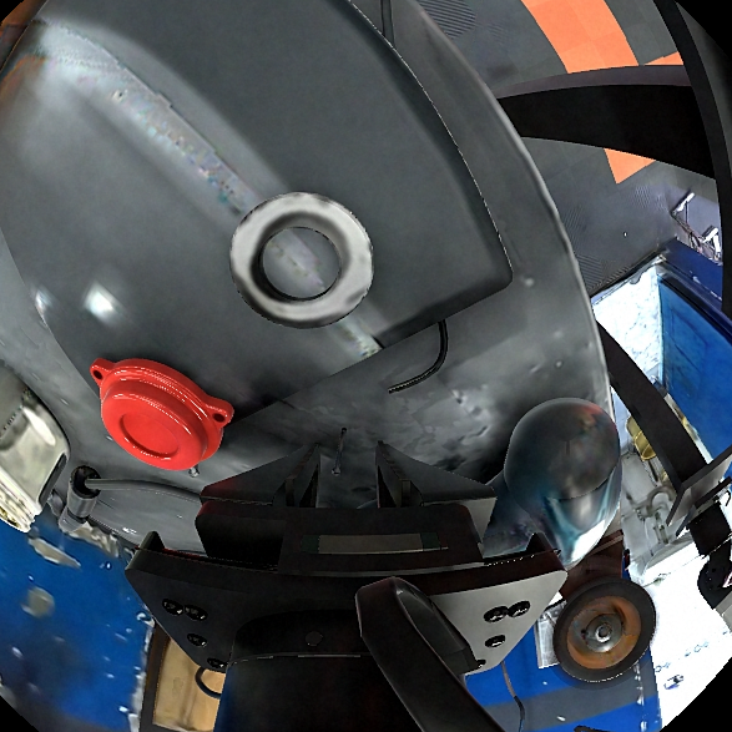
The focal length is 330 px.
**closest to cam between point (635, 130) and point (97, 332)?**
Point (97, 332)

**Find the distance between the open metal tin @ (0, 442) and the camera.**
104mm

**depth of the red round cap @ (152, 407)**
105mm

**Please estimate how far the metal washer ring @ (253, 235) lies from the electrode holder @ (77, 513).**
295mm

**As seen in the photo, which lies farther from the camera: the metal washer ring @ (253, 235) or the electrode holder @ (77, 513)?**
The electrode holder

